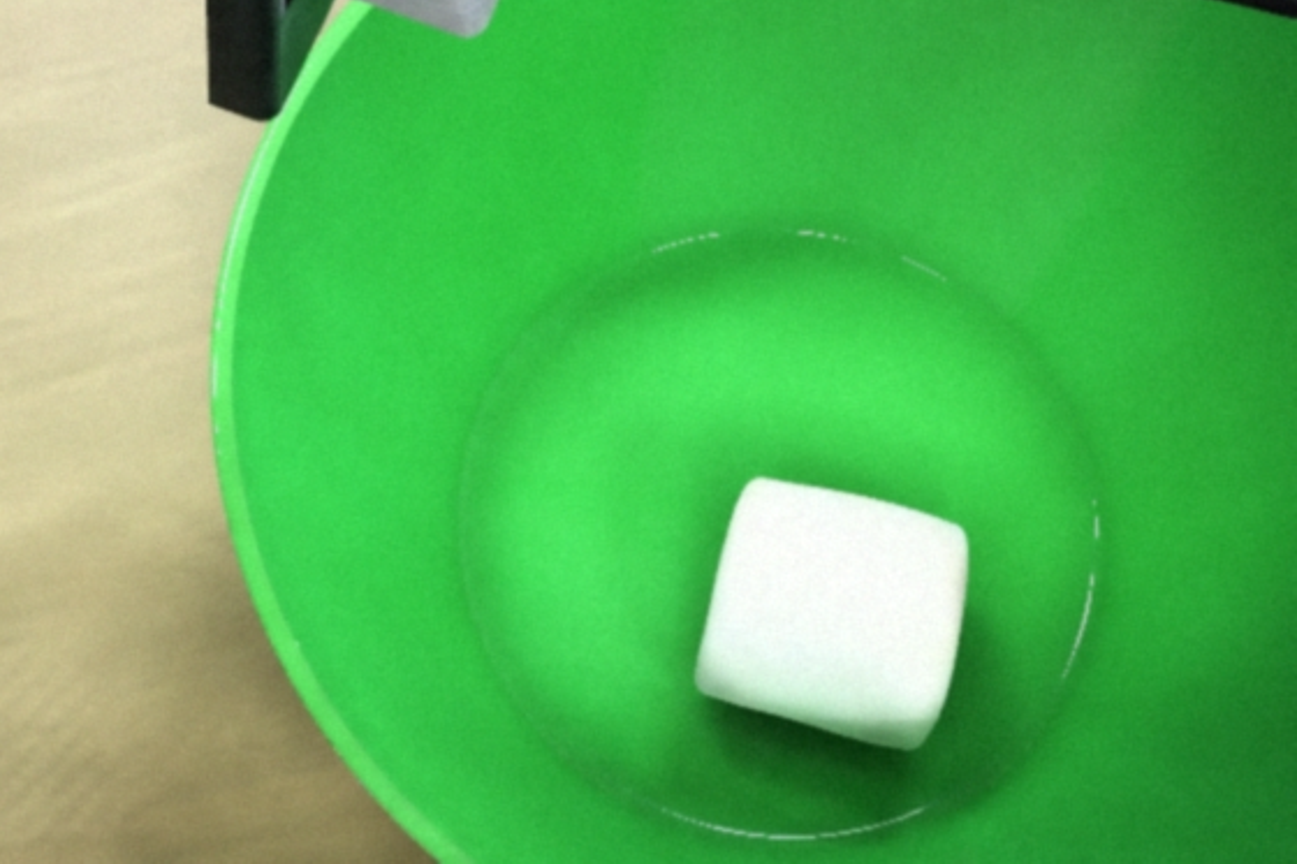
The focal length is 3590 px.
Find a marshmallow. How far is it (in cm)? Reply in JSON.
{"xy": [825, 573], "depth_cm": 46.3}
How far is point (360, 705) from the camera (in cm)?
43.4
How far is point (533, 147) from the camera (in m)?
0.485
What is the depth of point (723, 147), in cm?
49.8
